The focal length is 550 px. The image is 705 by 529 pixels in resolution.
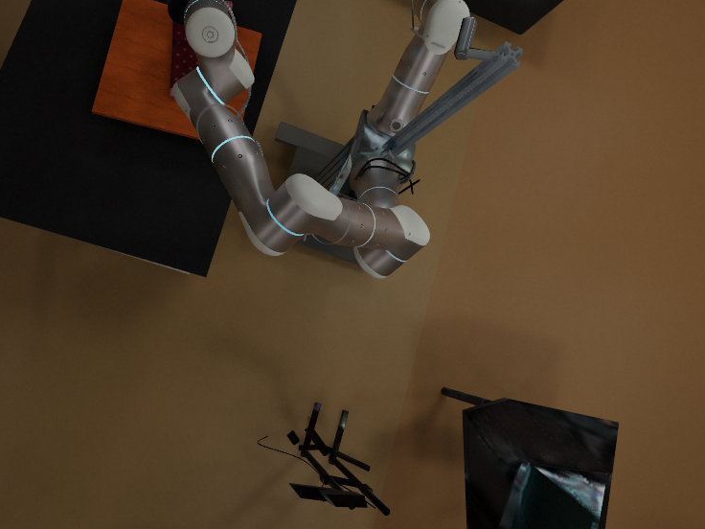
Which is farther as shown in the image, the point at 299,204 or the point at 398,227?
the point at 398,227

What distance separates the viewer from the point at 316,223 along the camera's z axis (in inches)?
41.78

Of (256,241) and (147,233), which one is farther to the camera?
(147,233)

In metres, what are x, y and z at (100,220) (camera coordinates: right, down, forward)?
(-0.690, -0.119, 1.468)

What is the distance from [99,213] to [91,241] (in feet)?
0.27

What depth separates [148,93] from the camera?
57.44 inches

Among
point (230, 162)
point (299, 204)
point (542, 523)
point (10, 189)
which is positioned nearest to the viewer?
point (299, 204)

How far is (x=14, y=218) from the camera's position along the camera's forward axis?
140.7 centimetres

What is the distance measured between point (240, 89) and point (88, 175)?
22.19 inches

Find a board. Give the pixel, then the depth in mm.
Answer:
(137, 27), 1464 mm

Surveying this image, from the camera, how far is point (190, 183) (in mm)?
1547

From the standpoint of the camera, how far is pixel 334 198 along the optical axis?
1093mm

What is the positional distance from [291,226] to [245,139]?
226 mm

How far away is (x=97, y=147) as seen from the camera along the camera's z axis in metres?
1.48

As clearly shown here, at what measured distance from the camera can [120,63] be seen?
144.3 cm

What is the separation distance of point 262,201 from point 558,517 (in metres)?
1.40

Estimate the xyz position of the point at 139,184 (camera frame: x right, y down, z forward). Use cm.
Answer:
(-59.8, -22.5, 150.6)

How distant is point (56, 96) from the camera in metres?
1.46
